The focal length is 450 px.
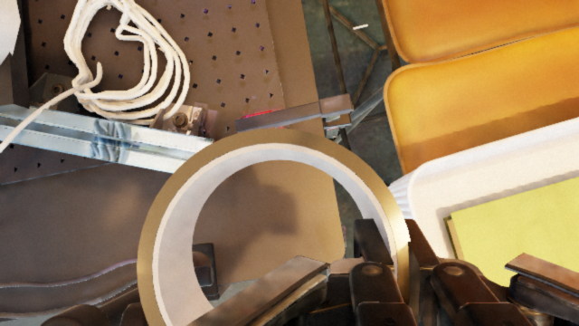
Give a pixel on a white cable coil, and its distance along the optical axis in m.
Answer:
[80,23], 0.468 m

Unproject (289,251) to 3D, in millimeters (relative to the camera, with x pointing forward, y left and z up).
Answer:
(467, 0, -91)

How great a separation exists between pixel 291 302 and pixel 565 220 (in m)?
0.457

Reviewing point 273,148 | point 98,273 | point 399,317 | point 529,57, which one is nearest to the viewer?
point 399,317

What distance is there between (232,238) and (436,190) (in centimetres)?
23.3

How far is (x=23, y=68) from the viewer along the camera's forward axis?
1.431 feet

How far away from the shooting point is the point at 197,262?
1.392ft

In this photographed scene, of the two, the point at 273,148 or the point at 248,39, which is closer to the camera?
the point at 273,148

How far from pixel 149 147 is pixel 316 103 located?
0.551 ft

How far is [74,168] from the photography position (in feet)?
1.553

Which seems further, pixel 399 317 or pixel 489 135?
pixel 489 135

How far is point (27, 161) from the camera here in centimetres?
47.6

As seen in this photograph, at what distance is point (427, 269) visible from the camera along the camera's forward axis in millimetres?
131

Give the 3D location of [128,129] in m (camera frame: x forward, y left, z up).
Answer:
(0.433, 0.154, 0.032)

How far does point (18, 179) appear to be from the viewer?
475 mm

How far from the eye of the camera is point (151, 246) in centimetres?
14.8

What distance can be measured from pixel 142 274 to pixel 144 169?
0.349 m

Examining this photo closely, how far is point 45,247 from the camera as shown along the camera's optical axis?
478mm
